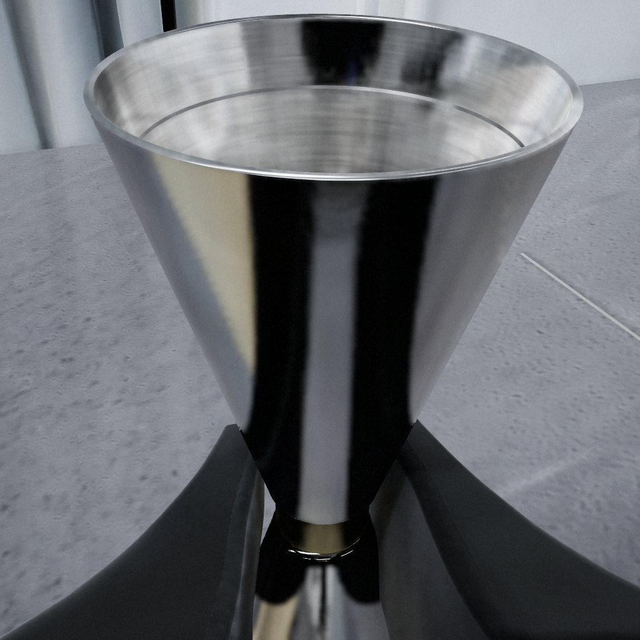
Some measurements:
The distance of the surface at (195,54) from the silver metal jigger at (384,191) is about 1.7 inches.
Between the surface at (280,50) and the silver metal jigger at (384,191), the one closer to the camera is the silver metal jigger at (384,191).
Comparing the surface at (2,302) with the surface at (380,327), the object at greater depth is the surface at (2,302).
